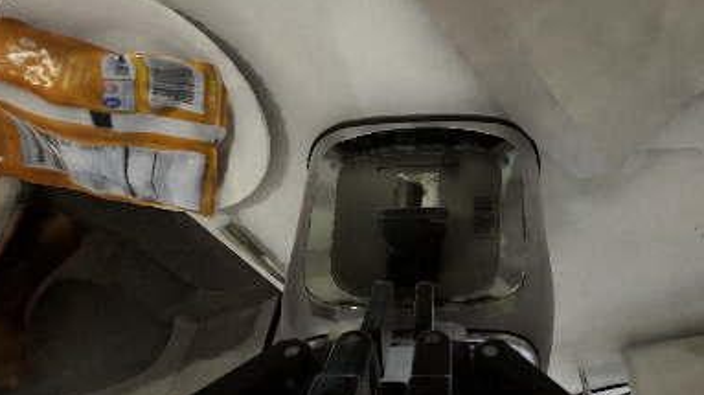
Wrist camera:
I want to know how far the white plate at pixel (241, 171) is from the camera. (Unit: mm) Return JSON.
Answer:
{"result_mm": 369}
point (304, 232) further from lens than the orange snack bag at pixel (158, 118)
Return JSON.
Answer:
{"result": false}
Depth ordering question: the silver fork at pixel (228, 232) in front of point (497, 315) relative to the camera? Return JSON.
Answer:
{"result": false}
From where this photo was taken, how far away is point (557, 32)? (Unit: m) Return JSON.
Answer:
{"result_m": 0.230}
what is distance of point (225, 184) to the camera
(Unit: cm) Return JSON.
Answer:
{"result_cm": 38.1}
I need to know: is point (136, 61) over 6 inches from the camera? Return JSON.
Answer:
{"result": true}
